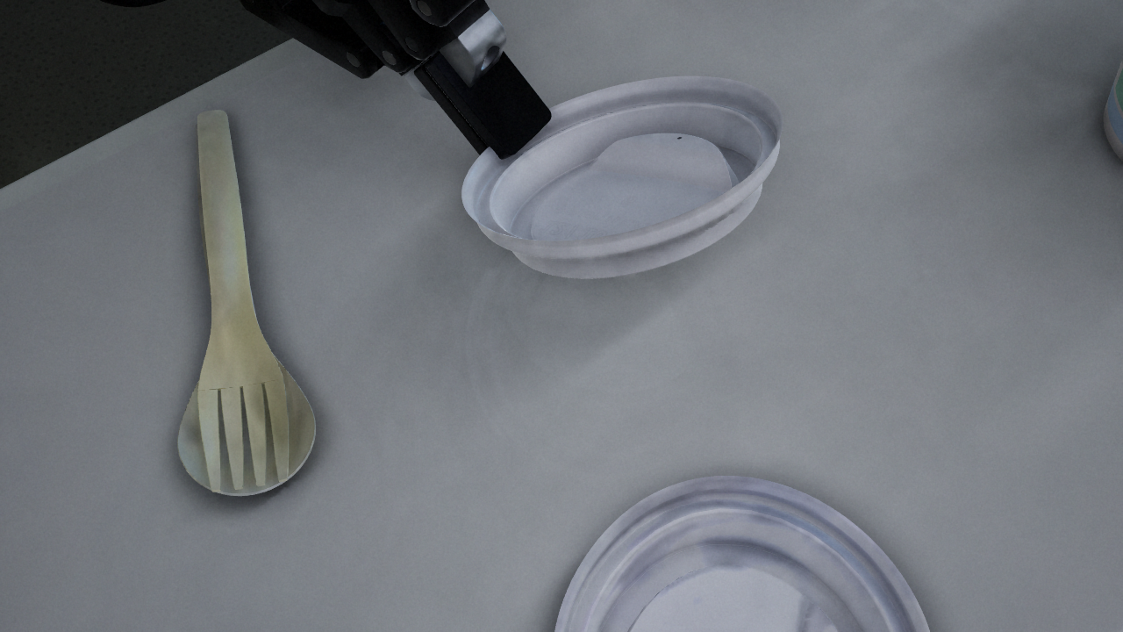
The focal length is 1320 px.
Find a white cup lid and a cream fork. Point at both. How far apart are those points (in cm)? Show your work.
White cup lid: at (705, 151), depth: about 38.0 cm
Cream fork: at (241, 347), depth: about 37.6 cm
Offset across the image: about 14.4 cm
Depth offset = 38.0 - 37.6 = 0.4 cm
Distance = sqrt(offset across the image^2 + depth offset^2) = sqrt(14.4^2 + 0.4^2) = 14.4 cm
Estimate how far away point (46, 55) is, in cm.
164.6
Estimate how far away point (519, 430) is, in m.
0.377
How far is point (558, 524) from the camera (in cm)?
36.1
